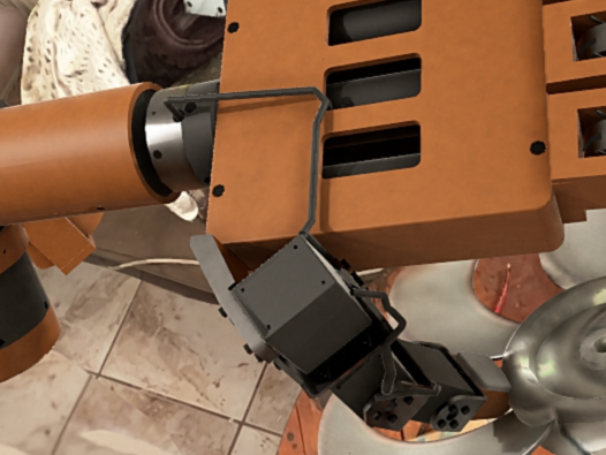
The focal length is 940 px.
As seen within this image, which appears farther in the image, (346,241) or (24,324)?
(24,324)

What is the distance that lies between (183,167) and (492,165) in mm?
124

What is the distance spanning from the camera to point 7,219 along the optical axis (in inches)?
16.00

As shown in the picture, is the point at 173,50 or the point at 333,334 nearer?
the point at 333,334

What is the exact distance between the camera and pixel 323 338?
1.059 ft

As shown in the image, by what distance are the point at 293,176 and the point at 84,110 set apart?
0.320ft

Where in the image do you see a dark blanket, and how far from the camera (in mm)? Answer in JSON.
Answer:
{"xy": [181, 33], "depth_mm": 1394}

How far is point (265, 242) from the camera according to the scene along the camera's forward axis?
333 mm

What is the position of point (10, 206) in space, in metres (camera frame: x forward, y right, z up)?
(0.397, -0.123, 0.009)

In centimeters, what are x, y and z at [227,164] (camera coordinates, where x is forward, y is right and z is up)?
(35.1, -2.8, 2.3)

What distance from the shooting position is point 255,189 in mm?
342

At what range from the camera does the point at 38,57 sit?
1594 mm

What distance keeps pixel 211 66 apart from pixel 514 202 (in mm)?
1137

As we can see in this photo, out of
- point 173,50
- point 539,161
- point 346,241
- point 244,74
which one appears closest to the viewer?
point 539,161

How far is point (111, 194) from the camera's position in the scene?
0.381m

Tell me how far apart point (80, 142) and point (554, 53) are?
183 millimetres

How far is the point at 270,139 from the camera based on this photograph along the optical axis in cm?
34.9

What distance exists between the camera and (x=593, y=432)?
385 mm
